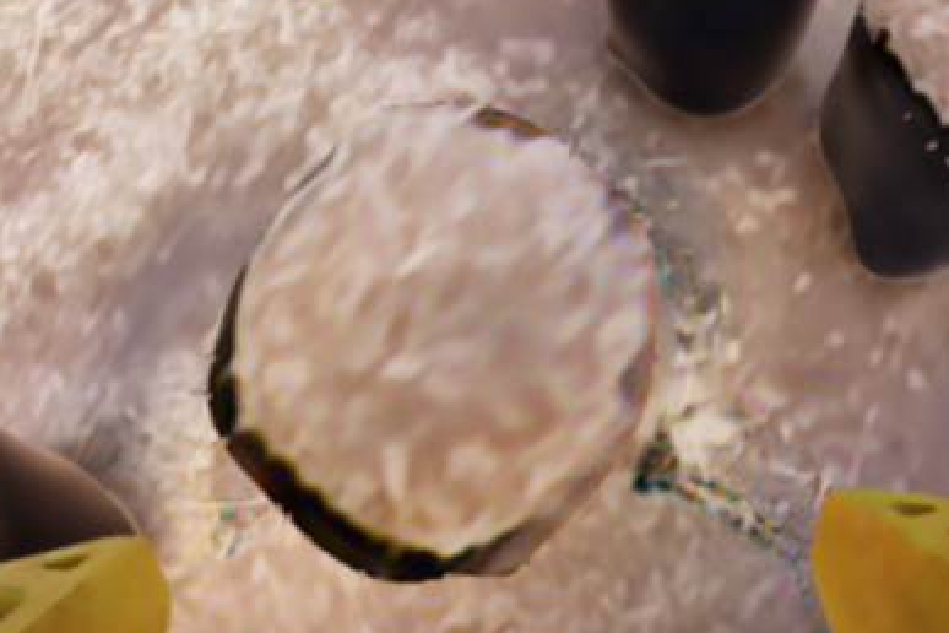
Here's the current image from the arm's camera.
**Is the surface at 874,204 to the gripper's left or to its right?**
For the surface at 874,204, it's right.

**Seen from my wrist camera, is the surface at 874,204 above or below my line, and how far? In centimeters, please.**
That's 0.8 centimetres up, gripper frame.

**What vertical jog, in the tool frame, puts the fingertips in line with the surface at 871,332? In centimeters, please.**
Shift 4.6 centimetres down.

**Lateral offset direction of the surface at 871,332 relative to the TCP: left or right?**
Going by the photo, right.

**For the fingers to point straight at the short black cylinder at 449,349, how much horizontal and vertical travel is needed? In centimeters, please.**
Shift 0.4 centimetres left and 0.2 centimetres up.

